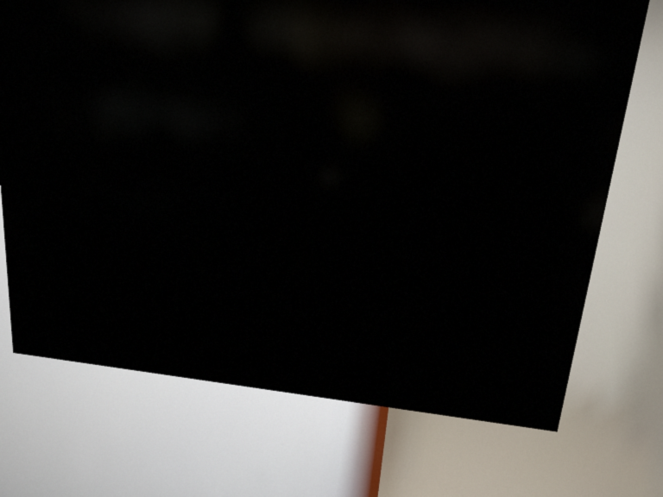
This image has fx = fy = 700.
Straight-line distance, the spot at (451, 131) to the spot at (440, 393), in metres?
0.79
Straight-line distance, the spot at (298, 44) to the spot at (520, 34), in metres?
0.57
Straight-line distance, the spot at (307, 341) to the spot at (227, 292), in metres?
0.28
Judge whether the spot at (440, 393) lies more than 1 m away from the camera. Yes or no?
yes
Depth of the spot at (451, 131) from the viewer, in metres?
1.88
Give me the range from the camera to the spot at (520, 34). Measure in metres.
1.78
